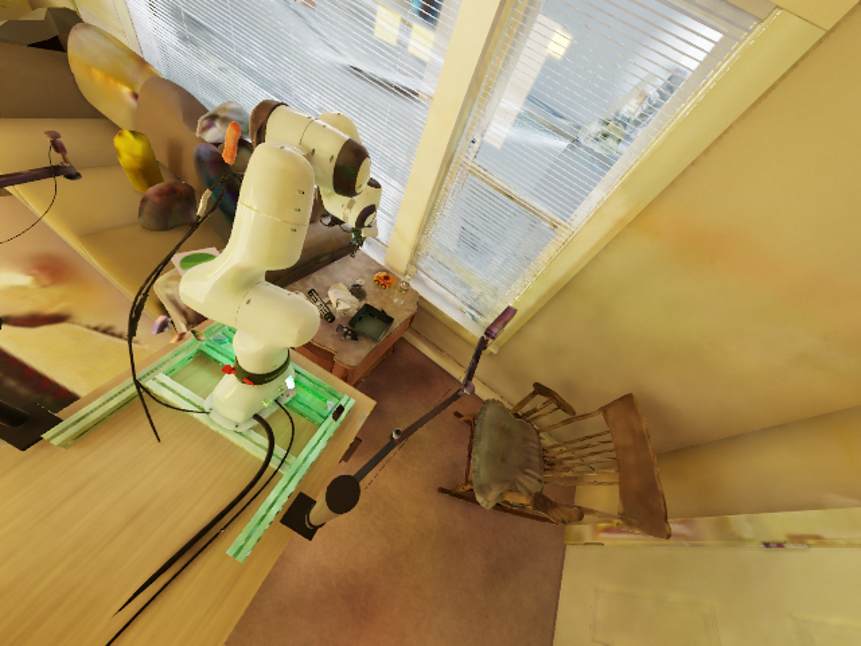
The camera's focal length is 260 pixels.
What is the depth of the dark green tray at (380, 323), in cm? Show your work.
Actual size ≈ 17.4 cm
Opposite edges: (355, 313), (385, 331)
Size in pixels = sqrt((385 - 355)^2 + (331 - 313)^2) = 35 px
Distance from the camera = focal length * actual size / size in pixels = 260 * 17.4 / 35 = 129.3 cm
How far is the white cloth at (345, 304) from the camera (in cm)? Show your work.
Actual size ≈ 16.0 cm
Opposite edges: (328, 293), (356, 312)
Size in pixels = sqrt((356 - 328)^2 + (312 - 293)^2) = 34 px
Distance from the camera = focal length * actual size / size in pixels = 260 * 16.0 / 34 = 122.4 cm
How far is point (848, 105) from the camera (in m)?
0.67
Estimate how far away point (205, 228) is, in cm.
145.8
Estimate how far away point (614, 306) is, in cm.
119.9
